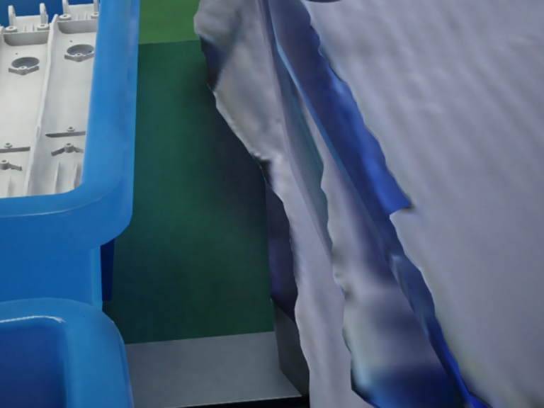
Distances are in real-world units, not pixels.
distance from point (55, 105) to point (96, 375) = 32.9 centimeters
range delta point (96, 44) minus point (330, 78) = 7.1 centimeters
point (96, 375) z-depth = 33.8 centimeters
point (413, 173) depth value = 38.4 centimeters
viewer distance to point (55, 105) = 65.1 centimeters
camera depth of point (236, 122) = 55.9 centimeters
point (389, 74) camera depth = 45.2 centimeters
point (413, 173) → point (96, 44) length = 18.8 centimeters
